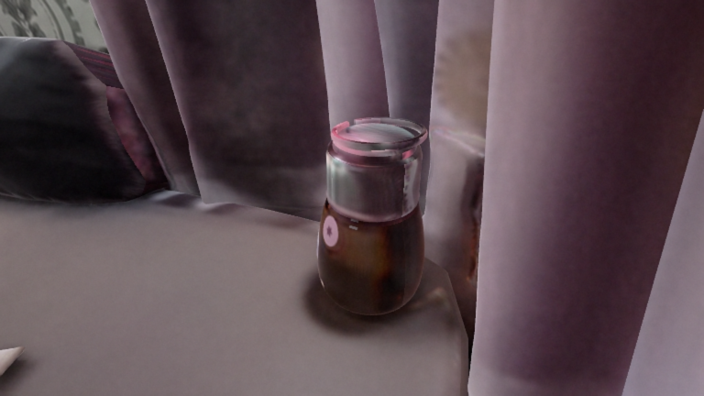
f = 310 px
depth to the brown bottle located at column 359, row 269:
20 cm.
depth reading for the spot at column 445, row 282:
27 cm.
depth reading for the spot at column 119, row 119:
33 cm.
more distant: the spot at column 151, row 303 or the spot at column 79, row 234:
The spot at column 79, row 234.
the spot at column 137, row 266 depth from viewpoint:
28 cm.
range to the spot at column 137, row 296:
25 cm.
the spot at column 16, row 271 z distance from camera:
28 cm.
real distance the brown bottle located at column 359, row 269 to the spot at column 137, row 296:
19 cm.
